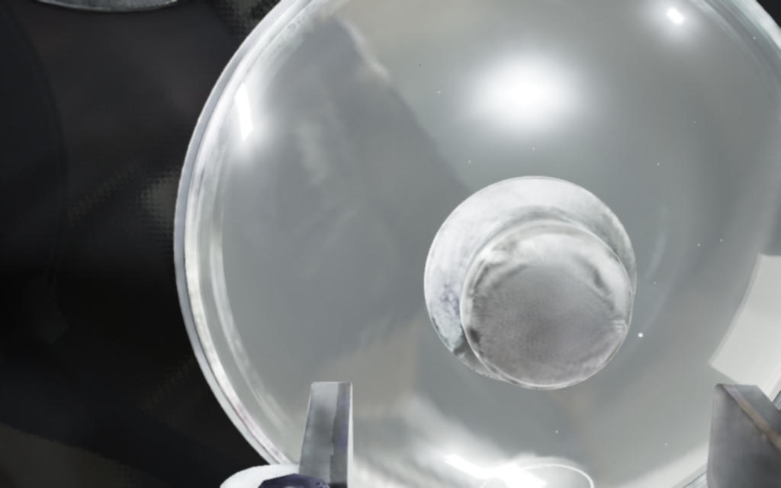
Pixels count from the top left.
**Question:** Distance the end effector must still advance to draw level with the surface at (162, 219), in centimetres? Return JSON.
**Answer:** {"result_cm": 17.3}

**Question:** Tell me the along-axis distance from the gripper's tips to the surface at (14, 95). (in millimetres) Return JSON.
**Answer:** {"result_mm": 172}

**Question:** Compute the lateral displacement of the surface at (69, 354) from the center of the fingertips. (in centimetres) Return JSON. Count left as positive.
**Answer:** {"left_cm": 15.2}

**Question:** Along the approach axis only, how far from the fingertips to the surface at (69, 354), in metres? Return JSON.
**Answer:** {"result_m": 0.170}

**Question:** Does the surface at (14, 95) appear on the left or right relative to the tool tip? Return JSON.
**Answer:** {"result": "left"}

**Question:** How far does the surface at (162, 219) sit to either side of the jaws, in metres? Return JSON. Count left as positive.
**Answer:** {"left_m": 0.112}

